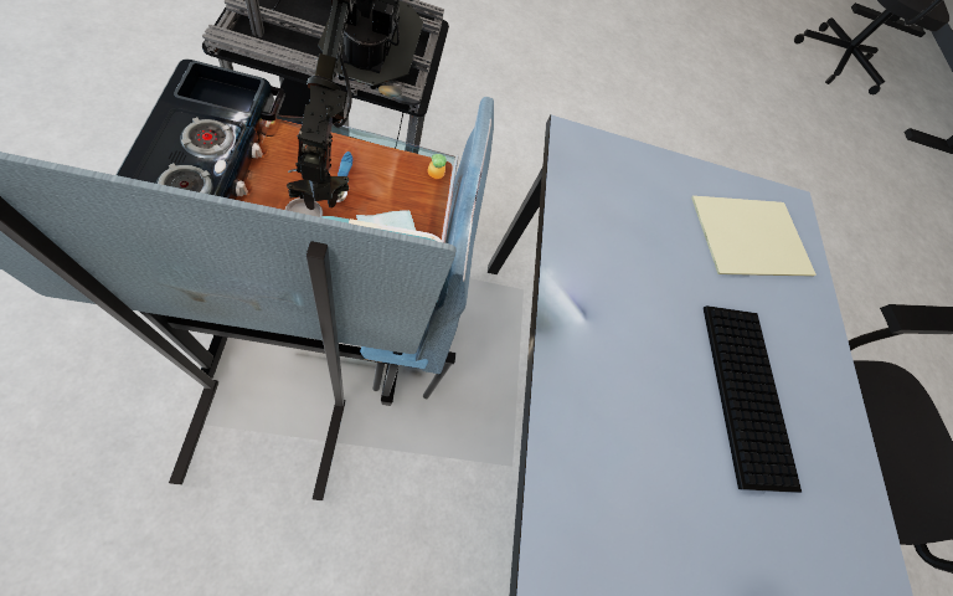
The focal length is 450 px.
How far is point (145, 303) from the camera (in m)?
0.793
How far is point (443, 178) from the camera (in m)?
0.976
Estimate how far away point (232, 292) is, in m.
0.715
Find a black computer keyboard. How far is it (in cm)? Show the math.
Position in the image: (763, 414)
Opposite edges: (725, 308), (770, 491)
Size in the image = sqrt((770 - 725)^2 + (491 - 308)^2) = 188 px
True size ≈ 35.5 cm
Depth = focal length * true size / size in the image = 450 * 35.5 / 188 = 85.0 cm
